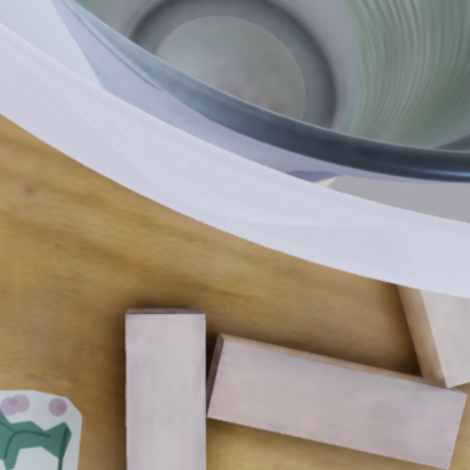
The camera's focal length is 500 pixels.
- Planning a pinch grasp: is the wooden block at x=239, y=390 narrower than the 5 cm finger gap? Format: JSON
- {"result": true}
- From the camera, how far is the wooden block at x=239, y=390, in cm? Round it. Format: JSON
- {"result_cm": 15}
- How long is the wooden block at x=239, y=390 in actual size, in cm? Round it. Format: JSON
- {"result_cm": 8}
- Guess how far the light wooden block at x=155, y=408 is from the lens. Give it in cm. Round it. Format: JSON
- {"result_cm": 15}
